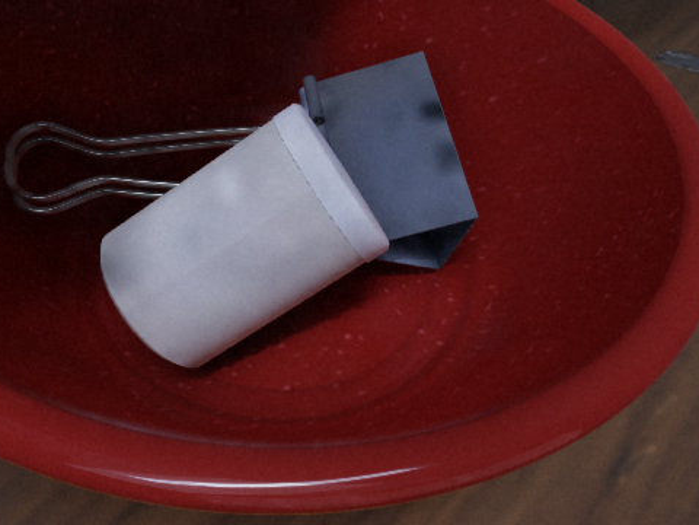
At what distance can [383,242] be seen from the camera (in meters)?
0.115

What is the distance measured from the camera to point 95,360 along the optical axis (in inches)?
4.81

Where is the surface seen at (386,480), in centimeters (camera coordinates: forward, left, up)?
(6.6, -0.4, -2.4)

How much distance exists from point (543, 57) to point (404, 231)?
0.059 metres

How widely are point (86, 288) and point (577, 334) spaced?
105 millimetres

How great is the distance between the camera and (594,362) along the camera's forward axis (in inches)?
3.16

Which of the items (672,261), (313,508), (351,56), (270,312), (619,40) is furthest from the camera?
(351,56)

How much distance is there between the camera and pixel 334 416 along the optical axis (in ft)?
0.410

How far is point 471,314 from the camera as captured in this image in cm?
14.4

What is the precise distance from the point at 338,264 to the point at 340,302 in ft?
0.118

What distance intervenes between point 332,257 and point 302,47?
0.093 metres

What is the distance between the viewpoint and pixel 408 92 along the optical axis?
15.3 centimetres

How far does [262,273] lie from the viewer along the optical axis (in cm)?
10.9

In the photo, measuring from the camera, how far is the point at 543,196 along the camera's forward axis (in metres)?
0.147

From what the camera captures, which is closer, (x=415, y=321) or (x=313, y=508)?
(x=313, y=508)

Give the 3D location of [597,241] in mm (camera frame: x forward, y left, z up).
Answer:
(124, -50, 4)

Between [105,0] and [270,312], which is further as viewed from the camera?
[105,0]
